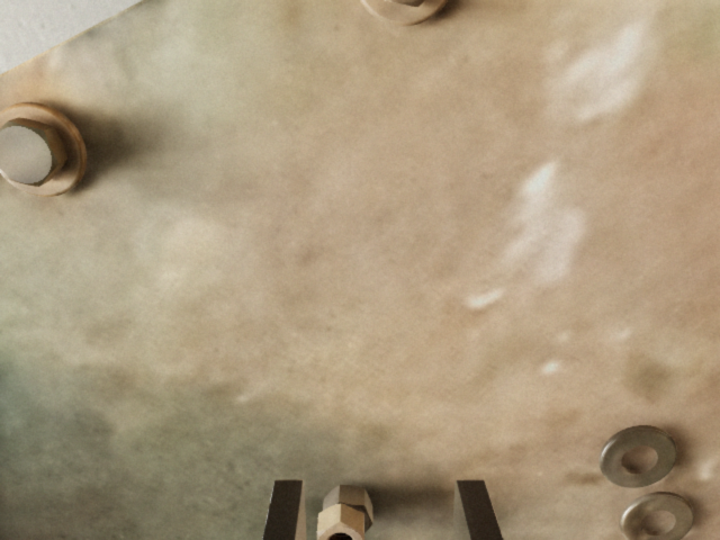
**Of the two, the point at x=289, y=327 and the lid bolt at x=20, y=152, which is closest to the camera?
1. the lid bolt at x=20, y=152
2. the point at x=289, y=327**
1

**Now find how far the lid bolt at x=20, y=152 is from the point at x=180, y=19.
1. 2.8 cm
2. 5.0 cm**
2

**Of the point at x=672, y=344 and the point at x=180, y=19, which lies nearer to the camera?
1. the point at x=180, y=19
2. the point at x=672, y=344**
1

